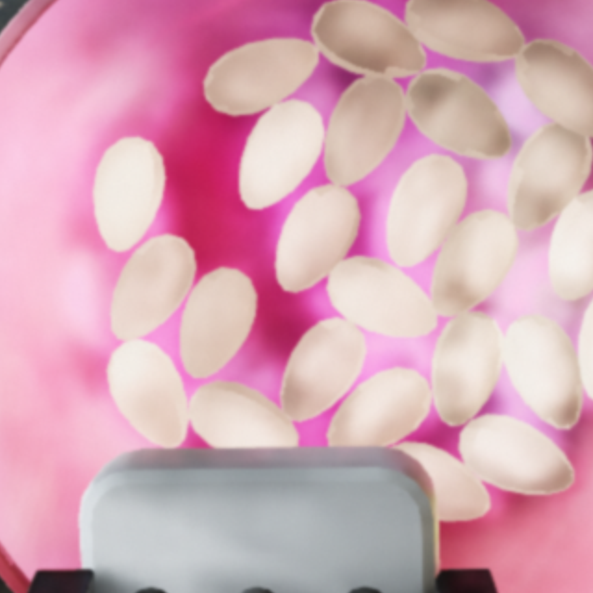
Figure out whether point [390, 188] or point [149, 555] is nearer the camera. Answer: point [149, 555]
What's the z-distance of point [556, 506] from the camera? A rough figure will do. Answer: 21 cm
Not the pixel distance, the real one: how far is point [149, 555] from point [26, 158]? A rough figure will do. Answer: 7 cm
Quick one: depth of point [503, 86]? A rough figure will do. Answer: 20 cm
